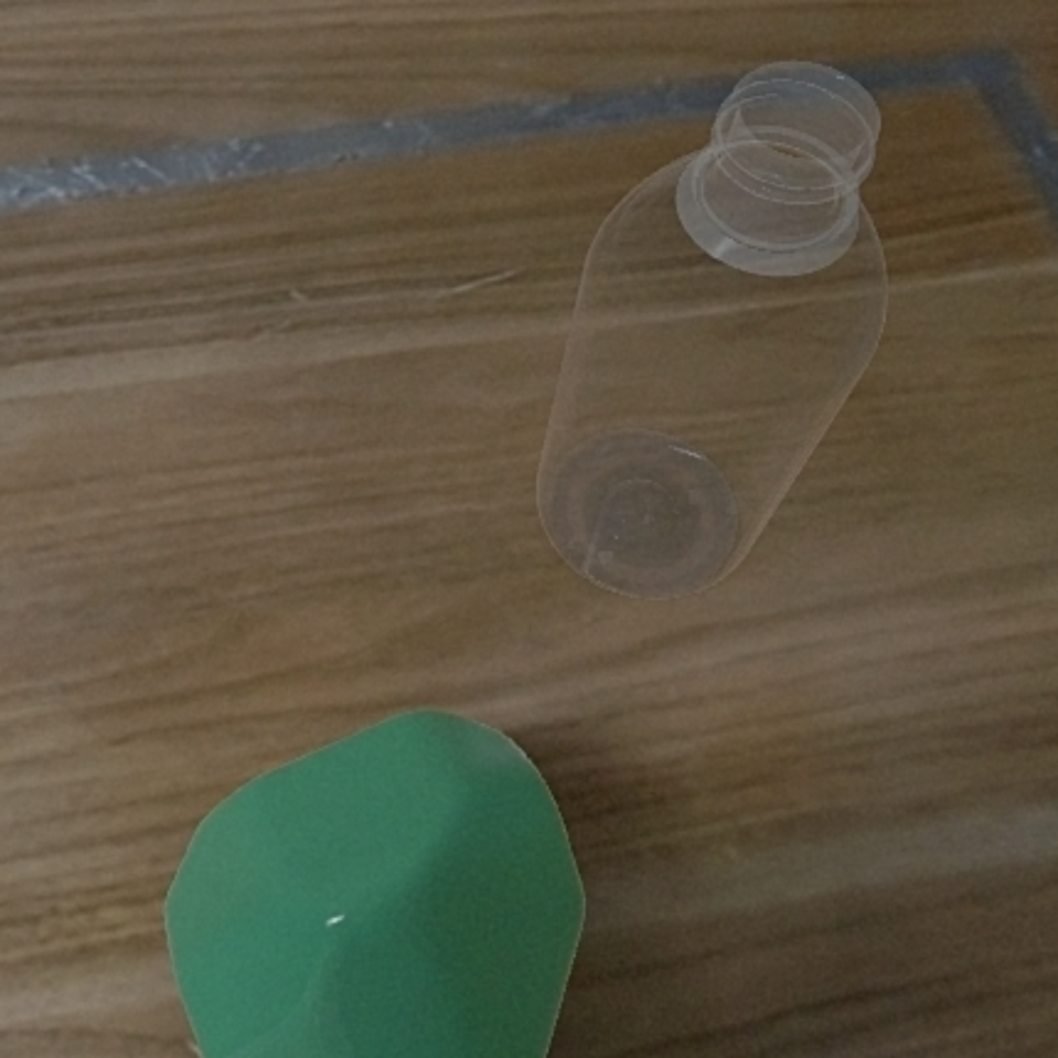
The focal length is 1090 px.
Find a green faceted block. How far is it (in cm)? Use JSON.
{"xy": [382, 855], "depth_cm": 17.4}
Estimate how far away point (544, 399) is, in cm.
32.2
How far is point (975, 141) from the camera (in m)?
0.37
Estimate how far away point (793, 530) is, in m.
0.30
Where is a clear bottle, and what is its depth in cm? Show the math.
Pixel: (722, 382)
Endpoints: (590, 246), (841, 406)
Size in the image = sqrt((841 - 590)^2 + (406 - 246)^2) = 298 px
True size: about 5.8 cm
Distance = focal length * true size / size in the image = 1090 * 5.8 / 298 = 21.2 cm
